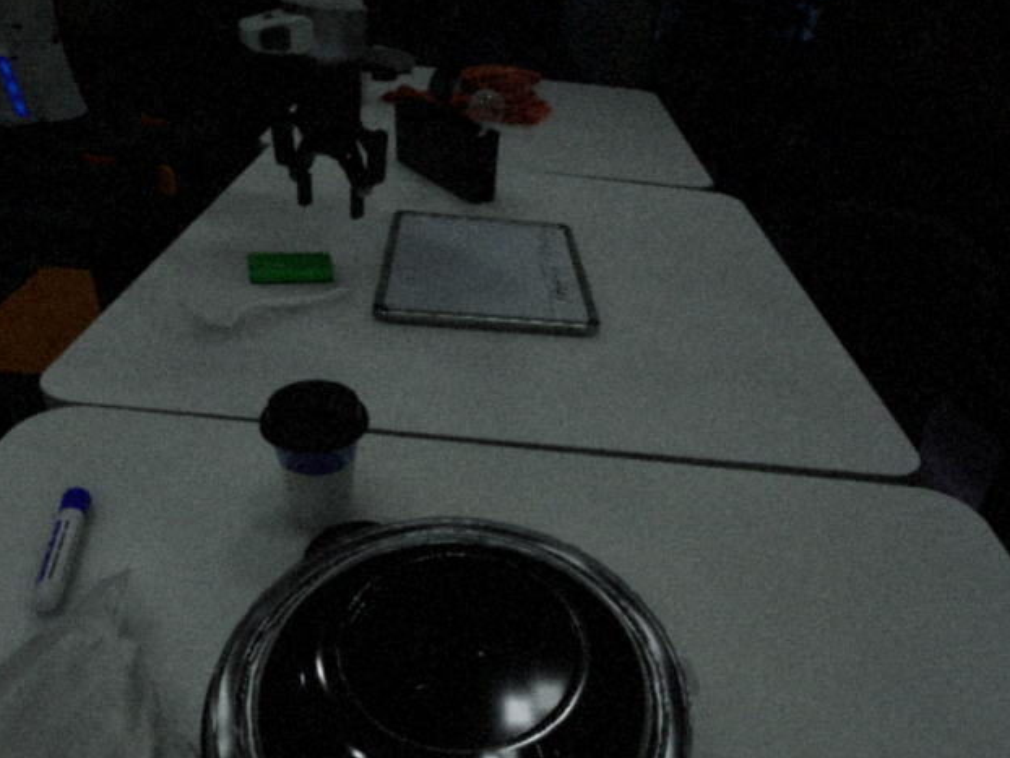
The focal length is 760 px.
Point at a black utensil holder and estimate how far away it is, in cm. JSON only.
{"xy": [460, 161], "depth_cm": 127.9}
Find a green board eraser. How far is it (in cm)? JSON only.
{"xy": [310, 268], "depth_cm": 97.8}
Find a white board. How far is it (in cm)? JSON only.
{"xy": [440, 265], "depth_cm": 105.4}
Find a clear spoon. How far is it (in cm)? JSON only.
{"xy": [205, 317], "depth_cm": 87.1}
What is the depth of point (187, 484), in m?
0.653
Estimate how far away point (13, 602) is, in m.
0.535
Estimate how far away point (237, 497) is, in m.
0.647
